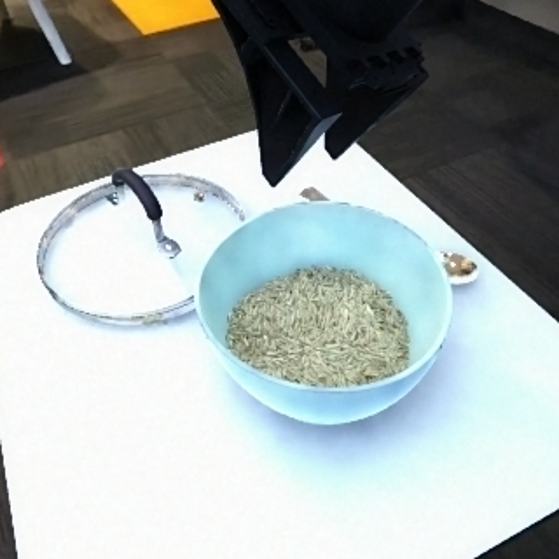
The Euclidean distance from pixel (42, 348) to the light blue bowl at (411, 276) measures 10.0 inches.
Between the light blue bowl at (411, 276) and the glass pot lid at (117, 236), the nearer to the camera turns out to be the light blue bowl.
The camera sees pixel (42, 348) at a depth of 18.0 inches.
